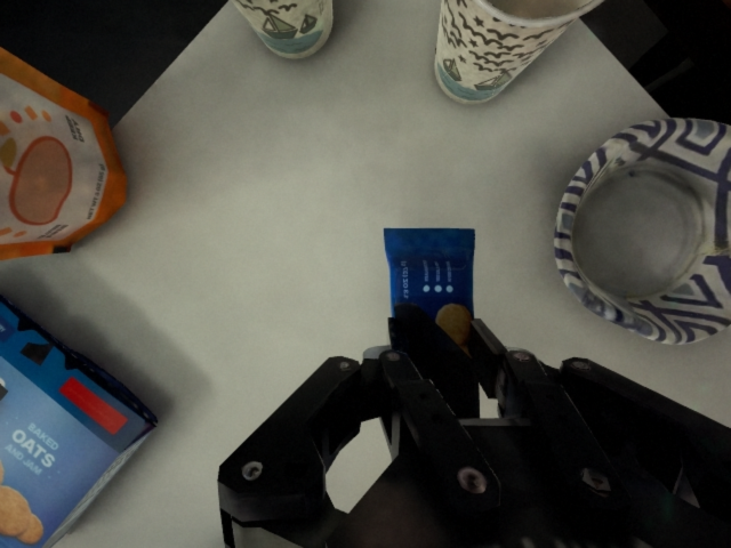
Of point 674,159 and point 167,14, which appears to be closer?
point 674,159

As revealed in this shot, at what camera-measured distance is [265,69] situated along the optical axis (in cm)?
25.8

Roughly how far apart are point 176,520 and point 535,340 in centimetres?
35.0

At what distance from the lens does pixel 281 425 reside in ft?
0.285

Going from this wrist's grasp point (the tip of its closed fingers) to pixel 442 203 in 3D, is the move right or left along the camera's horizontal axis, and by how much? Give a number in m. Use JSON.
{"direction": "right", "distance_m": 0.027}

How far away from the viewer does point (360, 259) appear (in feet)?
0.868

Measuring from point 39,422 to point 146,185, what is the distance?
0.198 meters

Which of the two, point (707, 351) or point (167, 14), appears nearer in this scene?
point (707, 351)

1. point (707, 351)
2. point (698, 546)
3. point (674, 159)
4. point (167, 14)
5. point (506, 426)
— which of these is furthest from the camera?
point (167, 14)

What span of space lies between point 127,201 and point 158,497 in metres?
0.261

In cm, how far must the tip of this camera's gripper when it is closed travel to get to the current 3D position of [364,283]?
10.6

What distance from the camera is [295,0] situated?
0.190 meters

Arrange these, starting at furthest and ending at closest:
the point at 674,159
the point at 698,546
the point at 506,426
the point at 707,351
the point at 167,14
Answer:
the point at 167,14
the point at 707,351
the point at 674,159
the point at 506,426
the point at 698,546

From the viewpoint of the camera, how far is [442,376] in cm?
15.1

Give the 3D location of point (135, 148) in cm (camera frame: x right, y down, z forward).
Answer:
(-19.0, -10.3, 26.8)

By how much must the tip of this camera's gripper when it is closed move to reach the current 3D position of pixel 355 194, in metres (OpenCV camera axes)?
(-0.042, -0.096, 0.092)

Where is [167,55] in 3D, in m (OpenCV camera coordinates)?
(-0.308, -0.340, 0.505)

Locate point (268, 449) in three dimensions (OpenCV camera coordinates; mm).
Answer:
(-23, 43, 79)

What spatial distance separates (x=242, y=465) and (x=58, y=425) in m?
0.272

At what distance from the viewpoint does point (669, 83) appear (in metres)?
0.379

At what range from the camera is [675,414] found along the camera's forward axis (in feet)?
0.298

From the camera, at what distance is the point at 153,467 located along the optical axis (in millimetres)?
288

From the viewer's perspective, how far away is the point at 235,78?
0.259 m

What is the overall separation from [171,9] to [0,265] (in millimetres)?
454

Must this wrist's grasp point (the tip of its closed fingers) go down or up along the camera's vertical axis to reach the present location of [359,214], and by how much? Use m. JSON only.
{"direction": "up", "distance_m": 0.080}

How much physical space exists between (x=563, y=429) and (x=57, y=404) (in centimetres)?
32.8
